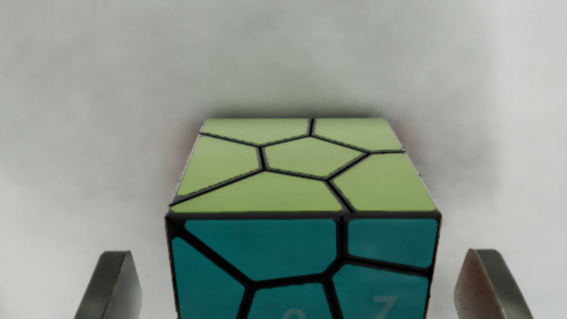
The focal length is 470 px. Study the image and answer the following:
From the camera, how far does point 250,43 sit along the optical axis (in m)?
0.139

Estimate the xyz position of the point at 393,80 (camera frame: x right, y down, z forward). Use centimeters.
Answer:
(3.3, -2.4, 14.4)

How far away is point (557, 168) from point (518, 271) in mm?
42

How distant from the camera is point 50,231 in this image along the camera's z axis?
166 millimetres

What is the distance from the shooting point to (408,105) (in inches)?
5.81

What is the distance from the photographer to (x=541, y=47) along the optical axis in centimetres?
14.0

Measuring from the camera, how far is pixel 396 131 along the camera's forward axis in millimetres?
151

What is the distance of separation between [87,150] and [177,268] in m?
0.071

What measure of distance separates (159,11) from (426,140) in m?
0.091

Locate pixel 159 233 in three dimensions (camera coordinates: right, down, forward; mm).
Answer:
(-44, 26, 167)

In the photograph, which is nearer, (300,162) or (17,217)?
(300,162)

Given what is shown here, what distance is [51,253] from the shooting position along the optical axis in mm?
170

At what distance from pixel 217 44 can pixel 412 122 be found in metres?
0.065

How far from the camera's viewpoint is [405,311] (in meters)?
0.107

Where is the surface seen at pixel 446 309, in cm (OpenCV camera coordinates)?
(6.2, 5.7, 18.2)

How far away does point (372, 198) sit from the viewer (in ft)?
0.334

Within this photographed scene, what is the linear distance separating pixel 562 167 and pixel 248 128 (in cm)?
10.4

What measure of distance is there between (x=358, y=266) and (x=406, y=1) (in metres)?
0.077

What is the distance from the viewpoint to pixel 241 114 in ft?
0.487

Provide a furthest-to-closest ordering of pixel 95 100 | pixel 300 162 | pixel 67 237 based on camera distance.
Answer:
pixel 67 237 > pixel 95 100 > pixel 300 162

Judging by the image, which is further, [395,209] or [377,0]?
[377,0]

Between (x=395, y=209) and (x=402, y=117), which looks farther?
(x=402, y=117)

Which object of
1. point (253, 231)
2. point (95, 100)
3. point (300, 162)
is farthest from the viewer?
point (95, 100)
